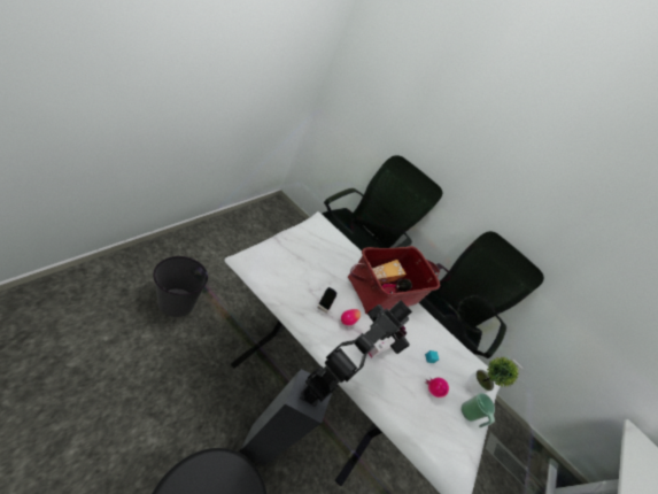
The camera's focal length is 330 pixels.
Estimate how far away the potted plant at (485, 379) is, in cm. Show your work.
Actual span ≈ 23.7 cm
Opposite edges: (467, 389), (515, 365)
Span in pixels = √((515 - 467)² + (389 - 365)²) = 54 px
Depth = focal length · actual span / span in pixels = 330 · 23.7 / 54 = 144.8 cm
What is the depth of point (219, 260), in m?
2.21
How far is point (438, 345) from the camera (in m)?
1.58
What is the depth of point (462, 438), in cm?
131.4
